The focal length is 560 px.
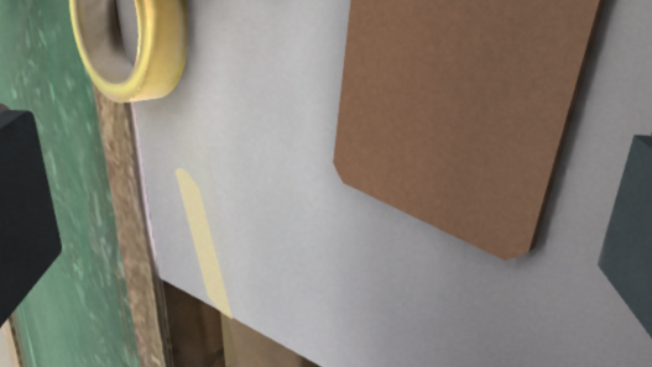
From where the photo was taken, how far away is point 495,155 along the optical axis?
0.187m

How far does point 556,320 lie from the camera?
19.2cm

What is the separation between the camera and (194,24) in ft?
0.995

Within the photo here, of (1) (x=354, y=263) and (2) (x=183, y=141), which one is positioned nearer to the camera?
(1) (x=354, y=263)

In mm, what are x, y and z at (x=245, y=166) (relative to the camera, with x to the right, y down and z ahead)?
(-43, -9, 300)

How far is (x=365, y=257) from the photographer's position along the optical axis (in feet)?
0.824

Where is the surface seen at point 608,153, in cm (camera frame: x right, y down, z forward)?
(8.5, -0.9, 16.7)

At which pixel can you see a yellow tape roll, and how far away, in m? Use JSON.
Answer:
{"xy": [89, 30], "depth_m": 0.353}

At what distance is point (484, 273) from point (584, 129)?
0.066 m

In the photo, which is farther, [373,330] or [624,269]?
[373,330]

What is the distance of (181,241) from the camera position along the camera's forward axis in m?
0.372

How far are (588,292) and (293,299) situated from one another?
0.157m

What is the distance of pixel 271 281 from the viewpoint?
1.011 ft

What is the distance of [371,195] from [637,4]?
0.117 meters

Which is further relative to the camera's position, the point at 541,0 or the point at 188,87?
the point at 188,87

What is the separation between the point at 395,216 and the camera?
0.233 meters

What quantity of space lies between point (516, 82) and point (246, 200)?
0.172 meters

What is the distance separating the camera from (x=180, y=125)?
33.9cm

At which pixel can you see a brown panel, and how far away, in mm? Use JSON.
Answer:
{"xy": [510, 59], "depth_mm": 176}
